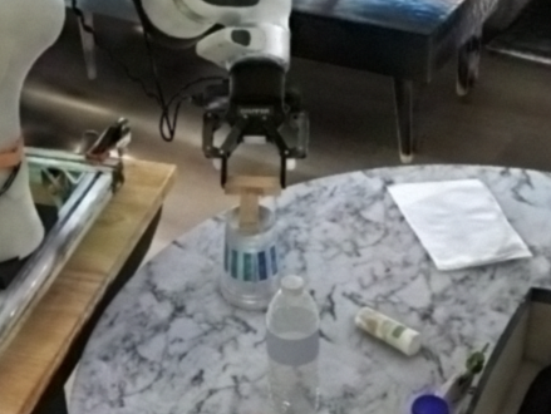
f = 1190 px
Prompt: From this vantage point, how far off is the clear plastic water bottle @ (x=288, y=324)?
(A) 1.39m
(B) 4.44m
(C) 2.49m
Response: A

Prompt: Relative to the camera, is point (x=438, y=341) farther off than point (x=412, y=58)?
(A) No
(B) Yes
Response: A

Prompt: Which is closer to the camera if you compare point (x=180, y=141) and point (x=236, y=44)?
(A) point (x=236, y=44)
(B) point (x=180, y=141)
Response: A

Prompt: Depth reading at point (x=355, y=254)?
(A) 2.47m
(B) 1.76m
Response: B

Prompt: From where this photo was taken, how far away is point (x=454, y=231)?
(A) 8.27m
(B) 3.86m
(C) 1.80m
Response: C

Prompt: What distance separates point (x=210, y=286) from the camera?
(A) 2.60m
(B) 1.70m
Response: B

